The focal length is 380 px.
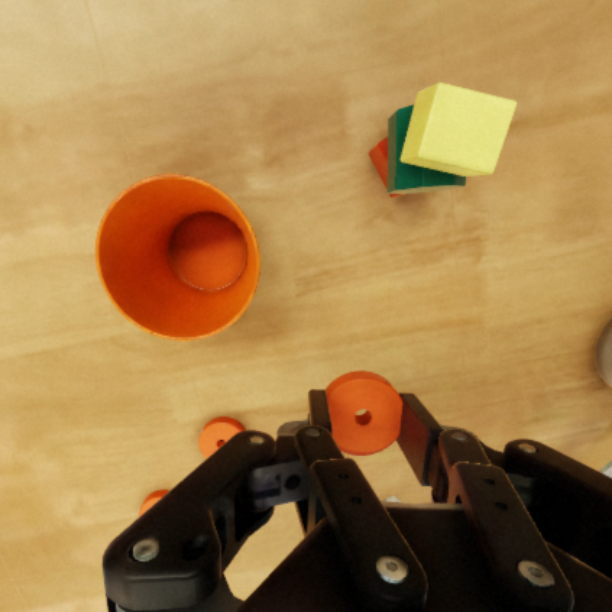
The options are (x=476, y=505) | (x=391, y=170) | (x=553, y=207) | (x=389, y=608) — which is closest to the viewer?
(x=389, y=608)

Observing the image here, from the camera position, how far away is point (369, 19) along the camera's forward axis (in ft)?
0.799

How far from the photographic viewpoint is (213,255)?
0.256m

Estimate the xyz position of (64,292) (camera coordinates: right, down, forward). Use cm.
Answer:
(-17.0, -0.6, 25.4)

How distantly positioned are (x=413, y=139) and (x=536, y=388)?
0.730 feet

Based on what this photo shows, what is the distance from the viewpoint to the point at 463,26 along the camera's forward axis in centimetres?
24.9

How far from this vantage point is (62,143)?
0.239 metres

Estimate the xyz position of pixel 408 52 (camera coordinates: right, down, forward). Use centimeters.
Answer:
(6.0, -14.9, 24.8)

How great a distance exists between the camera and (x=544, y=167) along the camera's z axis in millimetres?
267

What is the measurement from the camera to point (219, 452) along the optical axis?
4.09 inches

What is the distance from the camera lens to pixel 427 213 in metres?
0.266

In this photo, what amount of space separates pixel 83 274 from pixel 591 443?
410mm

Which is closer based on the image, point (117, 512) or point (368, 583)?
point (368, 583)

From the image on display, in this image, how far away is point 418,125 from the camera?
0.176 meters

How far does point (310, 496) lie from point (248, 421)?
0.194 m

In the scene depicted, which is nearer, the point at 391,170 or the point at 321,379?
the point at 391,170

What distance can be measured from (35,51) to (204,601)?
299mm
